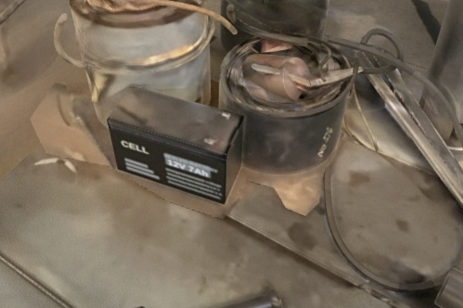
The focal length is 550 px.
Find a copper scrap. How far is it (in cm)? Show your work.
Position in the image: (293, 72)
Endpoints: (284, 98), (299, 58)
Size in the image = √((299 - 284)² + (98 - 58)²) = 43 px
Physical size ≈ 5.3 cm
Depth = focal length × physical size / size in the image = 550 × 5.3 / 43 = 67.8 cm
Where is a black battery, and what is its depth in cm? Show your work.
Position in the image: (162, 145)
Endpoints: (107, 118), (242, 162)
Size in the image = √((242 - 107)² + (162 - 118)²) = 142 px
Physical size ≈ 17.0 cm
Depth = focal length × physical size / size in the image = 550 × 17.0 / 142 = 65.8 cm
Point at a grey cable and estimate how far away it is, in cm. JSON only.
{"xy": [388, 57], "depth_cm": 61.3}
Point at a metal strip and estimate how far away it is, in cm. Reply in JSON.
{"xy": [457, 175], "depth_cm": 64.6}
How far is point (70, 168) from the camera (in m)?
0.719
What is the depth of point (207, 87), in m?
0.749
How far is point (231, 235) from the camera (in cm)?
63.1
